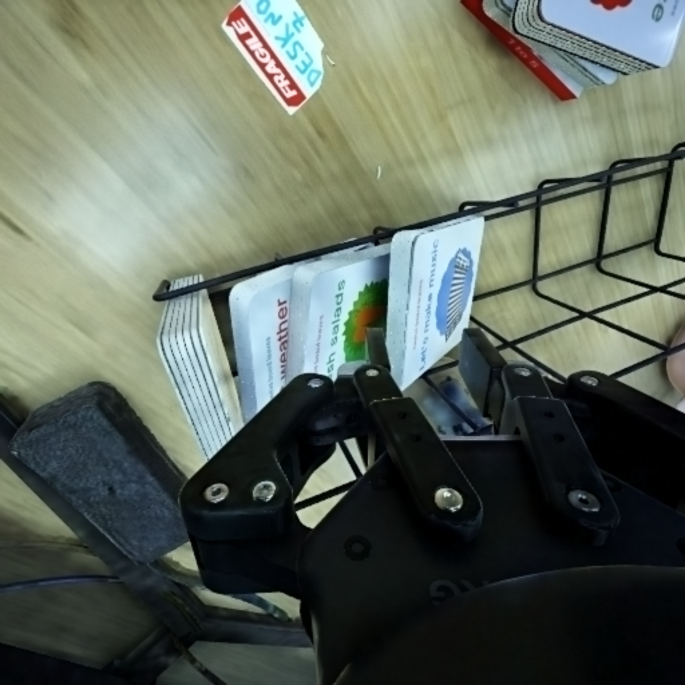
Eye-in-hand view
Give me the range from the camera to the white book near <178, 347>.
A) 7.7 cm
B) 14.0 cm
B
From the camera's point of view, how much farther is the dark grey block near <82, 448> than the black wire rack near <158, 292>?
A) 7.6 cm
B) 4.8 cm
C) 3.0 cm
C
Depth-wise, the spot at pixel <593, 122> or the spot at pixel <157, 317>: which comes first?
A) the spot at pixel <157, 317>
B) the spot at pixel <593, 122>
A
